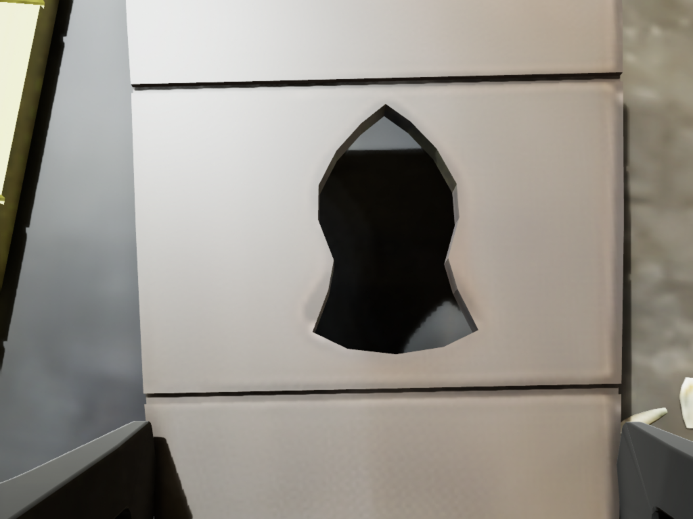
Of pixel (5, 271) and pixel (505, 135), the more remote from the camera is pixel (5, 271).
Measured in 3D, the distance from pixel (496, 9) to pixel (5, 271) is 5 inches.
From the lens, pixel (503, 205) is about 5 inches away.
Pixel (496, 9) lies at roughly 6 inches from the camera.
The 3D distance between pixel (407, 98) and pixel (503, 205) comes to 1 inch.
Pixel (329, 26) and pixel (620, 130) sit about 2 inches from each other.
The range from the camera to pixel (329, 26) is 5 inches.
